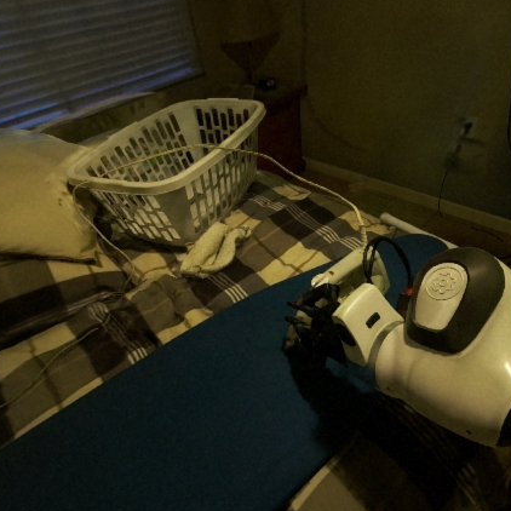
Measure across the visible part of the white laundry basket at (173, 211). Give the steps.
Real size ≈ 58.7 cm
Edges: (113, 216), (265, 109)
Apparent size = sqrt((265 - 113)^2 + (216 - 109)^2) = 186 px
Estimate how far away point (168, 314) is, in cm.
73.2
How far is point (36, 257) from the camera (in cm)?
73.7
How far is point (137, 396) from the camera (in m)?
0.572
